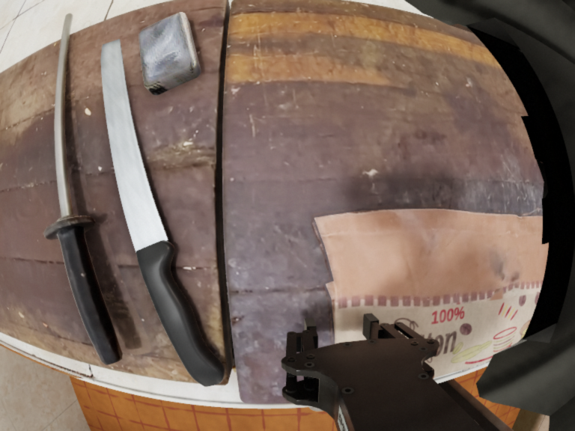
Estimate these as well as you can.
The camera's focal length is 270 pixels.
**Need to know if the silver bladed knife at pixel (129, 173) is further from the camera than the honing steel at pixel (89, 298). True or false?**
true

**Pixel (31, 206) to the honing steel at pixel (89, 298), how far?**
153 millimeters

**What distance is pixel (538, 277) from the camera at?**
214 millimeters

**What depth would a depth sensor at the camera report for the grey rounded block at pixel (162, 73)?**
188 millimeters

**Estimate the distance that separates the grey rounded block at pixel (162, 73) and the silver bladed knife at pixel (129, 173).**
91 millimeters

